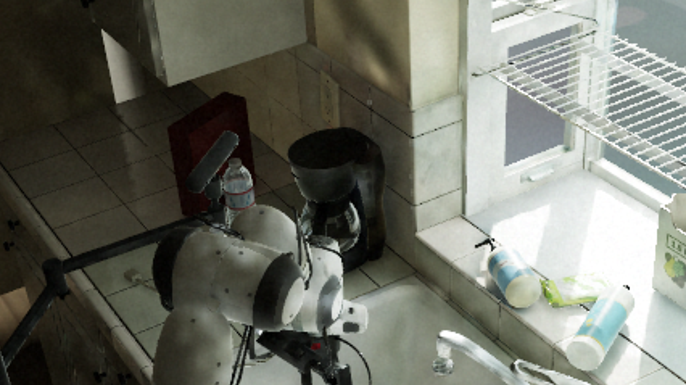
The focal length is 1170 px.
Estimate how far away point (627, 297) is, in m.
2.037
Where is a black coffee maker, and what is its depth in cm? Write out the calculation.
Location: (329, 176)
Edges: (320, 130), (382, 254)
Span in the image = √((382 - 320)² + (254 - 130)²) = 139 px
True span ≈ 28.7 cm
Distance = focal length × true span / span in the image = 1170 × 28.7 / 139 = 241.6 cm
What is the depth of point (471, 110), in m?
2.229
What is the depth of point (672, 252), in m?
2.045
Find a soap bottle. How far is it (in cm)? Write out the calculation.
Location: (511, 266)
Edges: (496, 248), (532, 304)
Span in the image = √((532 - 496)² + (304 - 248)²) = 67 px
True span ≈ 12.7 cm
Distance = focal length × true span / span in the image = 1170 × 12.7 / 67 = 221.8 cm
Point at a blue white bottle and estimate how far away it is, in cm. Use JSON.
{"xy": [609, 321], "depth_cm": 198.9}
